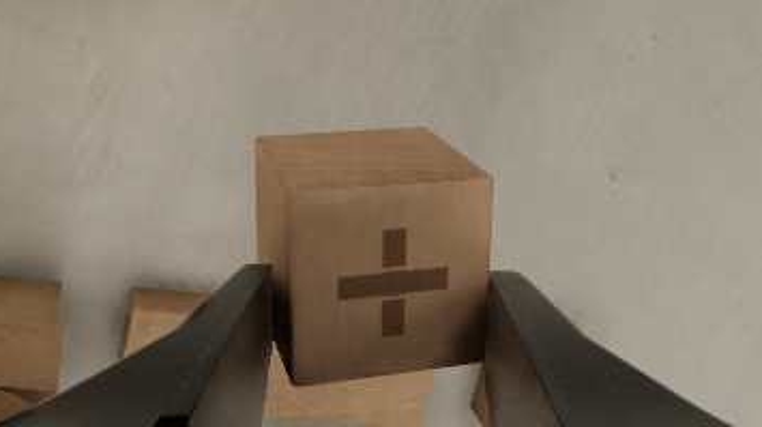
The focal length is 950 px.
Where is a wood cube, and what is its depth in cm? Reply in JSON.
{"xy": [378, 288], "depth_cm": 13.5}
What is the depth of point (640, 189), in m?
0.302
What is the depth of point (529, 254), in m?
0.298
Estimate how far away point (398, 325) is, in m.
0.137
